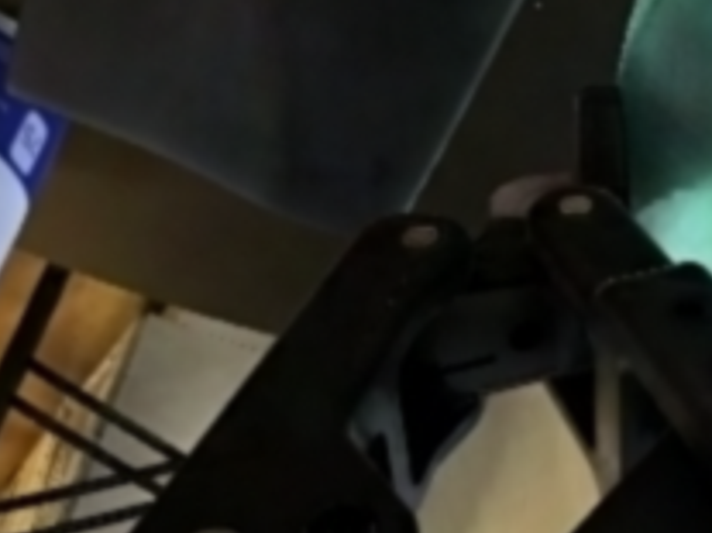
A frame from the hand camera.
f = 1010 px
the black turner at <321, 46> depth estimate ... 0.203m
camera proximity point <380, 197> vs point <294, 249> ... point <380, 197>
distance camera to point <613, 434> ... 0.105m
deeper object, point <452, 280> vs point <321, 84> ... point <321, 84>
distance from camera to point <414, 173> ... 0.215m
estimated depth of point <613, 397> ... 0.102m
